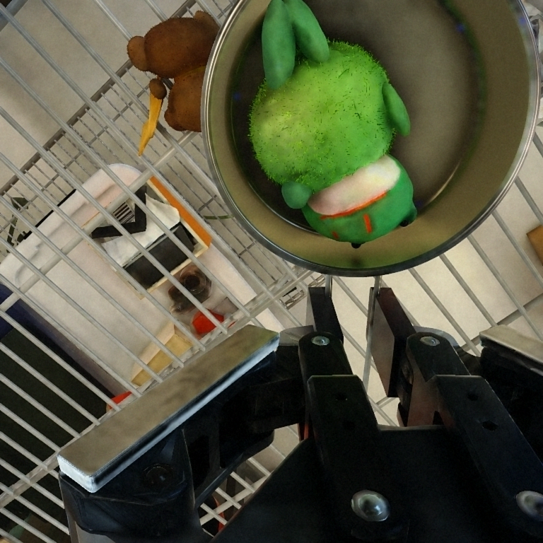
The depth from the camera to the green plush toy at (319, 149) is 136 mm.
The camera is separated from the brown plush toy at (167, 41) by 220 mm.
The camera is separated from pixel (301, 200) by 146 mm.
